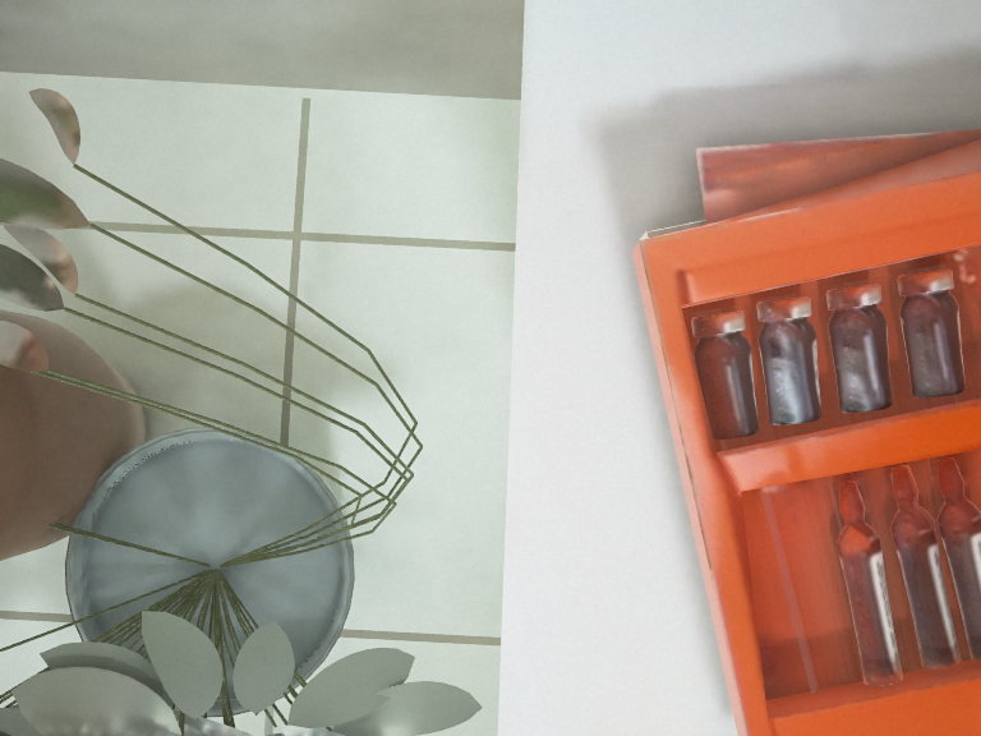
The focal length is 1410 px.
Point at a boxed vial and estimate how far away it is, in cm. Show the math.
Location: (852, 343)
Opposite edges: (852, 286), (867, 411)
Apparent size = sqrt((867 - 852)^2 + (411 - 286)^2) = 126 px
Actual size: about 5.0 cm
Distance from the camera = focal length * actual size / apparent size = 1410 * 5.0 / 126 = 56.0 cm
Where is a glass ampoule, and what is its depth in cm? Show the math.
Location: (943, 638)
Opposite edges: (901, 569), (941, 562)
Apparent size = sqrt((941 - 901)^2 + (569 - 562)^2) = 41 px
Actual size: about 1.5 cm
Distance from the camera = focal length * actual size / apparent size = 1410 * 1.5 / 41 = 51.6 cm
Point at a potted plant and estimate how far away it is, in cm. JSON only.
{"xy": [162, 559], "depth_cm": 123.9}
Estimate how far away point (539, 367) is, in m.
0.618
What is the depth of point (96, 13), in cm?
123.4
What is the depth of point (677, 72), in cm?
62.1
